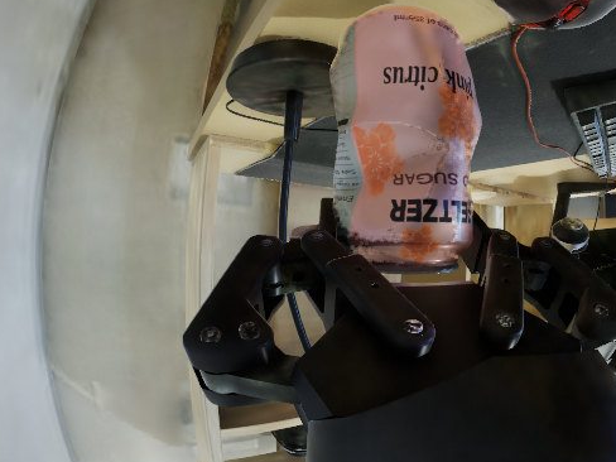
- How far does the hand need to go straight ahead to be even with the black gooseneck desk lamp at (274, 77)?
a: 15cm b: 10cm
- b
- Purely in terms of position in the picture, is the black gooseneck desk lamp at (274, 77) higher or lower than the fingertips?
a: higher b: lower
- a
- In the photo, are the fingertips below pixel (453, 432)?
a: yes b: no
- b
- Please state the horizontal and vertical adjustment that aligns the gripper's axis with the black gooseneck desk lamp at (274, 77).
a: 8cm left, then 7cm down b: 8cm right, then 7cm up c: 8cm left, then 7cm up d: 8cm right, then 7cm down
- c
